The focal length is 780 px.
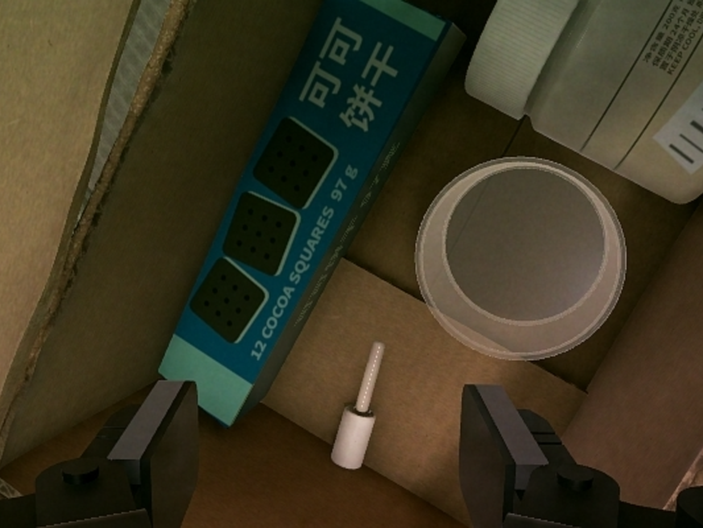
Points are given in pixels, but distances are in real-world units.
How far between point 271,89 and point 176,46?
9.7 cm

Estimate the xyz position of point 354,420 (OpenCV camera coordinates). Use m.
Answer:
(0.001, 0.077, 0.388)

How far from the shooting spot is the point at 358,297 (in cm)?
39.0

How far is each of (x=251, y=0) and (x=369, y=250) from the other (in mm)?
160

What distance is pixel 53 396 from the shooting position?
0.957 feet

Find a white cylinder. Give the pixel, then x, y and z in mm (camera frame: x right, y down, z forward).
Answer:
(367,394), at (8, 65, 391)

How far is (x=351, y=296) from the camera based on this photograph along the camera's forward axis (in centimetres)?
39.1

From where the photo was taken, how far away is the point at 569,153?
14.23 inches

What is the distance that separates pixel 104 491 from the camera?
104mm

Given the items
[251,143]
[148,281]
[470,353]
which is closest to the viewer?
[148,281]

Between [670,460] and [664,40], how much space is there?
141 mm

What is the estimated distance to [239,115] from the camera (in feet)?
1.008

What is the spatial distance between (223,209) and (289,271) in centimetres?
4.1

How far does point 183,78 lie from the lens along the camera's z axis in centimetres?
24.7

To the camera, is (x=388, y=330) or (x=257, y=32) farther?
(x=388, y=330)

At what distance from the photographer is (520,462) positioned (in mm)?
118

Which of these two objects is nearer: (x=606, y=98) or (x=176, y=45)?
(x=176, y=45)

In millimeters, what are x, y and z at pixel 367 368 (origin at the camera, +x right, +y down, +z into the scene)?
(8, 52, 391)
